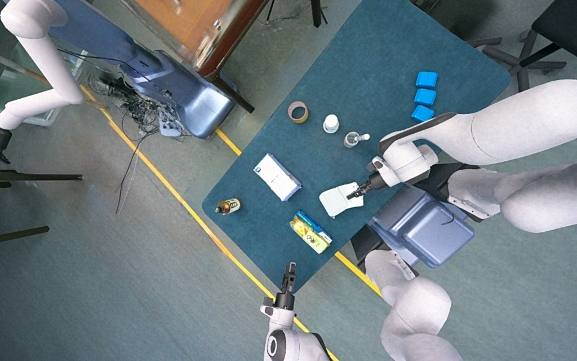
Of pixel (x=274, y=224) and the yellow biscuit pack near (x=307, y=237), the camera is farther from pixel (x=274, y=224).
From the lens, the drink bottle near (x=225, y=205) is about 87 centimetres away.
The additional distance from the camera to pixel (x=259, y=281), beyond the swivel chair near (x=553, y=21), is 92 centimetres.
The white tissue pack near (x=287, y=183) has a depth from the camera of 85 centimetres.
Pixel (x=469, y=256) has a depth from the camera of 145 centimetres.
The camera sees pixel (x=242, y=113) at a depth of 178 centimetres.
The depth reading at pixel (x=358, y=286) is 164 centimetres.
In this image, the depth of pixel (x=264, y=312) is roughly 67 centimetres.
